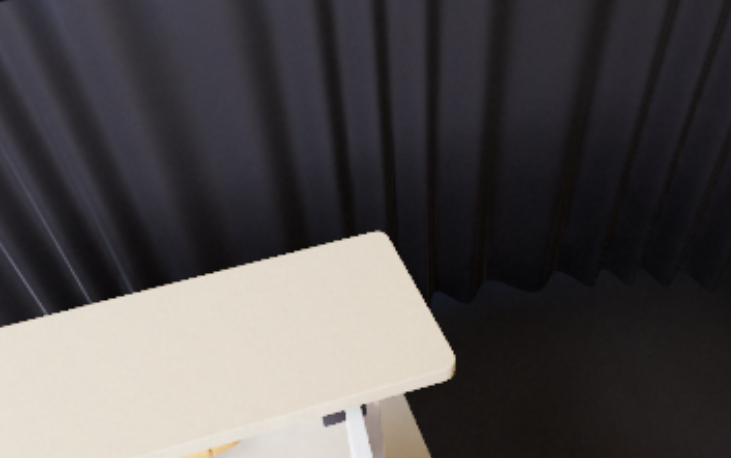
Need depth of the surface at (665, 98) from the camera. [m] 1.28 meters.
Can you see whether the surface at (270, 65) or the surface at (259, 413) is farther from the camera? The surface at (270, 65).
What distance is the surface at (32, 191) from the camera at? [m] 0.97 meters.
distance the surface at (259, 413) and the surface at (32, 191)
[m] 0.95 meters.
the depth at the surface at (723, 239)? [m] 1.47 meters.
